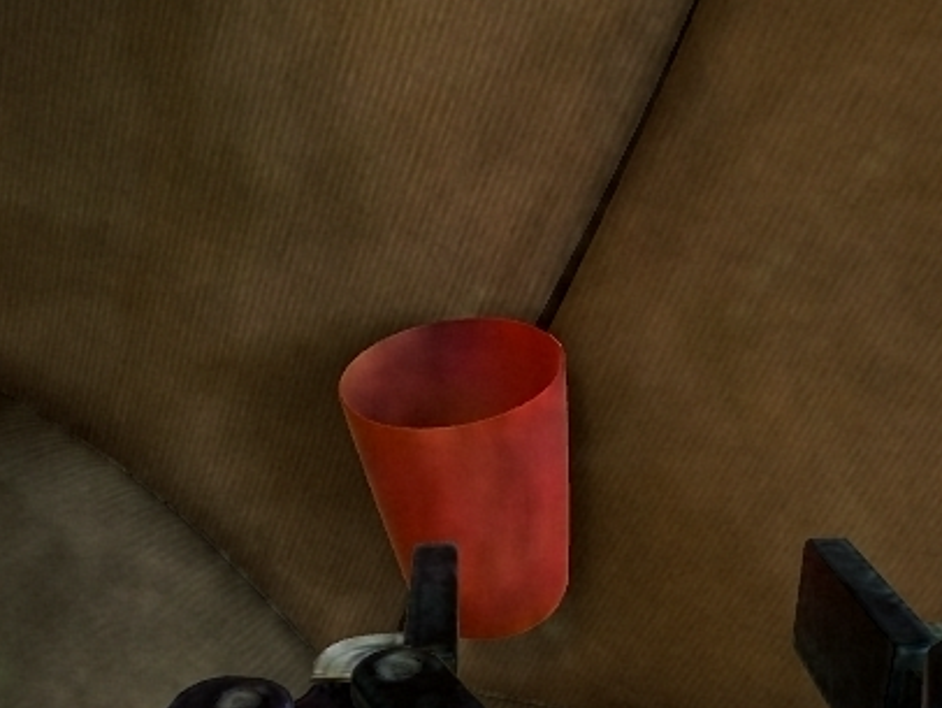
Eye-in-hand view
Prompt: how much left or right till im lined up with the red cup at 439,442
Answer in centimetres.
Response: left: 3.4 cm

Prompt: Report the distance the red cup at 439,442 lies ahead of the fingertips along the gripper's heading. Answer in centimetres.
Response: 12.4 cm

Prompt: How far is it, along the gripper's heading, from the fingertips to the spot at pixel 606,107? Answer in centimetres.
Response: 17.6 cm

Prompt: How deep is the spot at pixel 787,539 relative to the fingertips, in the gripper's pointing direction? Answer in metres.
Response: 0.154 m

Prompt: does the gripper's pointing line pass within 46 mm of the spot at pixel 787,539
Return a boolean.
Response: false

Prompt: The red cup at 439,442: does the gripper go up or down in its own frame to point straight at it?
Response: down

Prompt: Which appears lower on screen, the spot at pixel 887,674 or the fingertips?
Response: the spot at pixel 887,674

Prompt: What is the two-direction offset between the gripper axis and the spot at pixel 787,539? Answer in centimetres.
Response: right: 8.4 cm, down: 6.1 cm

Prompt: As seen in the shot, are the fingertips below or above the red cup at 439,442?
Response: below

